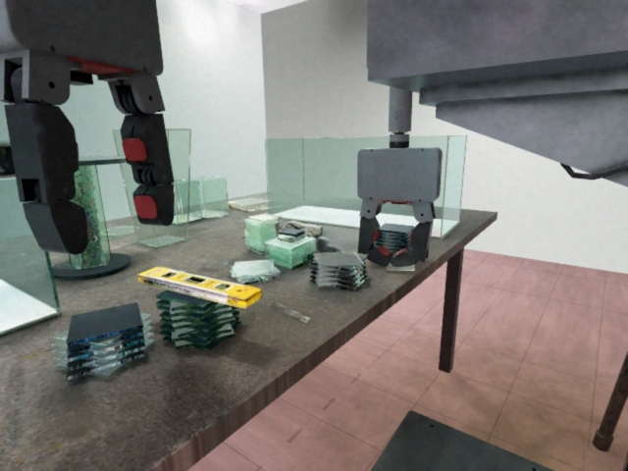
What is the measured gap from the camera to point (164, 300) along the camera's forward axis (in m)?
0.555

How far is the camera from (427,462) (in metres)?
0.723

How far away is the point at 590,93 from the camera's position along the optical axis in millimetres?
304

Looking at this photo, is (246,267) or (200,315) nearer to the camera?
(200,315)

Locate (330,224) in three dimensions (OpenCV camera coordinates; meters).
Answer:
(0.057, -0.040, 1.292)

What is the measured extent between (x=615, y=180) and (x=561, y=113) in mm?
71

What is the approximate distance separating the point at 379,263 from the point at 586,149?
0.576 metres

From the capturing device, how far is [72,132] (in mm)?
355

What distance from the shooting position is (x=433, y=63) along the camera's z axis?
28.2cm

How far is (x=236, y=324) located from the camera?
604mm

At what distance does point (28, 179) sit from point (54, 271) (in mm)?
613

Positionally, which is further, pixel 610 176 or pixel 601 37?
pixel 610 176

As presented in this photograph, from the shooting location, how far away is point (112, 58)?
38.9cm

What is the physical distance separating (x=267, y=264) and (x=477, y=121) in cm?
58.4

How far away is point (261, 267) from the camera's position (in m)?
0.828

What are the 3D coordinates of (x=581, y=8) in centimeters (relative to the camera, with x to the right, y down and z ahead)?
(16.4, -13.9, 22.5)

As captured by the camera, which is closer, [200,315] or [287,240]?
[200,315]

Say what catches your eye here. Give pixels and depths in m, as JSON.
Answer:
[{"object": "small glass tank", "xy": [213, 189], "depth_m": 1.439}, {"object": "yellow spirit level", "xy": [192, 281], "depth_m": 0.565}]
